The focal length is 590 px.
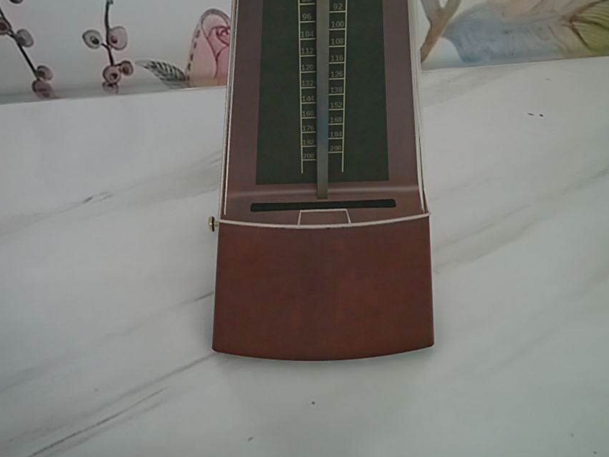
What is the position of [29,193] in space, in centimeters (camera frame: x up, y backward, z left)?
(2.0, -33.2, 15.8)

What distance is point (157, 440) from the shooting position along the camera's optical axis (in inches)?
8.65

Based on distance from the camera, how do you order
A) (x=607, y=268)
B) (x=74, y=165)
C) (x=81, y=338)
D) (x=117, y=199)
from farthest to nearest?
(x=74, y=165)
(x=117, y=199)
(x=607, y=268)
(x=81, y=338)

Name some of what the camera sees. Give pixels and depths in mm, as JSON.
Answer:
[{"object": "brown metronome", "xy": [367, 292], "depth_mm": 223}]

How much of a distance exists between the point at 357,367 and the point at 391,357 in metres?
0.01

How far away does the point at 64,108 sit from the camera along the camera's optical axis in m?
0.40

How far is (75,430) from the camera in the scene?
0.22 meters

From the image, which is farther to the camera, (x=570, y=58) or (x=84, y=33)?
(x=570, y=58)

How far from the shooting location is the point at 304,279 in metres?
0.22

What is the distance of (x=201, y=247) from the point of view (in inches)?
11.72

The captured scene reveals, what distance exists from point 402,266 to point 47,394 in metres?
0.15

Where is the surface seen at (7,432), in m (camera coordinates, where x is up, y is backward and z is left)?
(-0.078, -0.222, 0.114)

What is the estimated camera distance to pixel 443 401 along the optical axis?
0.23 m

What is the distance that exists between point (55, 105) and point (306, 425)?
30.0 centimetres

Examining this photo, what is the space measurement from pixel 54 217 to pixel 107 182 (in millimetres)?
38

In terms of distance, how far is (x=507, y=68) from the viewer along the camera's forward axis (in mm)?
438

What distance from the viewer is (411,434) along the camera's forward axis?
222 mm

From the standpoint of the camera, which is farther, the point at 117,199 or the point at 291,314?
the point at 117,199
